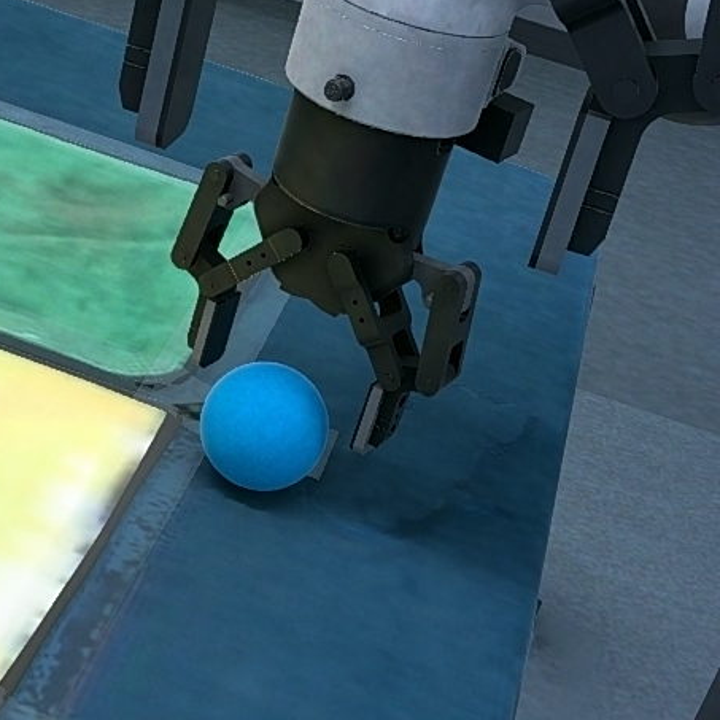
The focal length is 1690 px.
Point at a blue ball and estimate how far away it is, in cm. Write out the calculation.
Position in the image: (277, 441)
Endpoints: (200, 426), (328, 426)
Size in pixels = 328 - 200 = 128 px
Real size ~ 6.1 cm
Depth = focal length * real size / size in pixels = 1690 * 6.1 / 128 = 80.5 cm
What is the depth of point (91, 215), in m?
1.038
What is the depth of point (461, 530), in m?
0.834
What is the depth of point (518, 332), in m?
1.050
